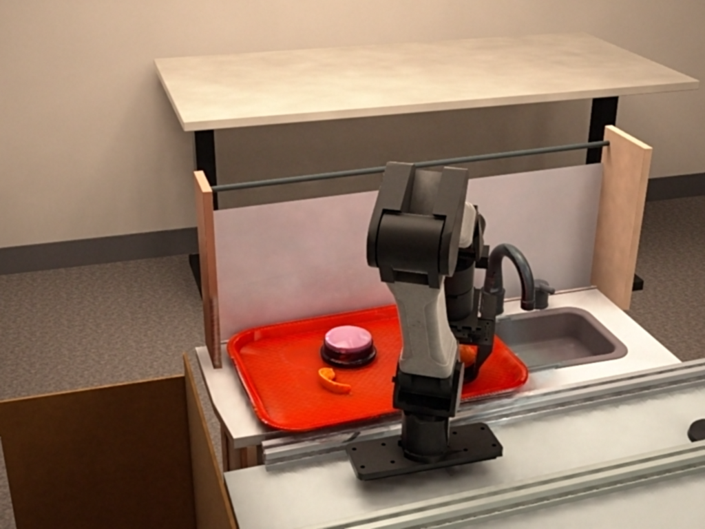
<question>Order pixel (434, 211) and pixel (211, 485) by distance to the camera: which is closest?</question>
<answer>Pixel (434, 211), I think.</answer>
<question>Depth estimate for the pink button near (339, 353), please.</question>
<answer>Roughly 150 centimeters.</answer>
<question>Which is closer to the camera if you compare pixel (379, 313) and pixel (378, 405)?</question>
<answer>It's pixel (378, 405).</answer>
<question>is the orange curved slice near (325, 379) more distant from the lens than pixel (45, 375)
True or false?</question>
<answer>false</answer>
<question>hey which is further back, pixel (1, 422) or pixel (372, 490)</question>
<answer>Pixel (1, 422), it's more distant.</answer>
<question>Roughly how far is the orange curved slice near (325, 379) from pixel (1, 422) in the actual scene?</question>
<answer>About 53 centimeters, straight-line.</answer>
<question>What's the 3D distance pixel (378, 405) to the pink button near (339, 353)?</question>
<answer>Approximately 12 centimeters.</answer>
